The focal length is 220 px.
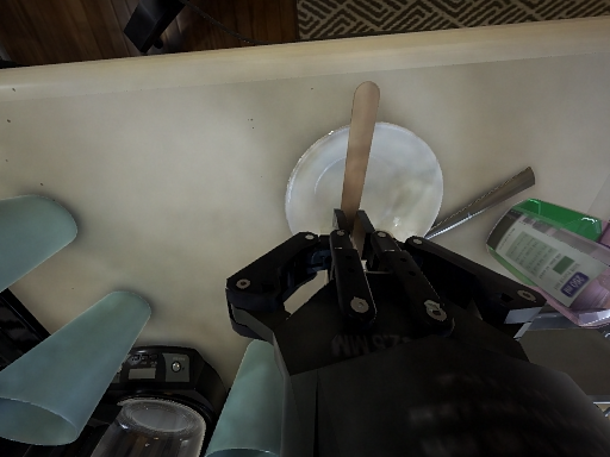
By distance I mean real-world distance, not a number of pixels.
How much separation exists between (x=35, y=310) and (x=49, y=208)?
20.3 cm

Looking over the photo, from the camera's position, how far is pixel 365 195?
0.722 ft

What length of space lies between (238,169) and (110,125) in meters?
0.116

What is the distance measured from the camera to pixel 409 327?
0.247ft

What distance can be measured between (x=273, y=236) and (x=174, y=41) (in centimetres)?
110.2

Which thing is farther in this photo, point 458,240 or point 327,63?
point 458,240

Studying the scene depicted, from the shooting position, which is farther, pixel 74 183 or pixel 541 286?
pixel 74 183

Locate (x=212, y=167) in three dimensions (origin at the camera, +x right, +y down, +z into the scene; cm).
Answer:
(-8.9, -5.9, 21.2)

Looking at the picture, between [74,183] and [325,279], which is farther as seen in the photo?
[74,183]

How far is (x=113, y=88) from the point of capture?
0.183m

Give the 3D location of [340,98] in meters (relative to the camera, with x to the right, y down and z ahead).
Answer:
(0.029, -0.109, 0.184)

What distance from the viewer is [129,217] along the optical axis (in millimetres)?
238

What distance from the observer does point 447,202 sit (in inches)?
8.90

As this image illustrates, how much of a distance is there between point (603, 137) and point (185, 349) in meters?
0.537

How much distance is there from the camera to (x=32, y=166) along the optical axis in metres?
0.213

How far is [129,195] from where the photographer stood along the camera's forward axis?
0.226m

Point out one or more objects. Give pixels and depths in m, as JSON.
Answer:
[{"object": "blue cup", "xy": [44, 382], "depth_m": 0.182}, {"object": "metal fork", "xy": [480, 204], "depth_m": 0.218}, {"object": "wooden fork", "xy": [372, 93], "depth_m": 0.130}]

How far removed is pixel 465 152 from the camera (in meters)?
0.203
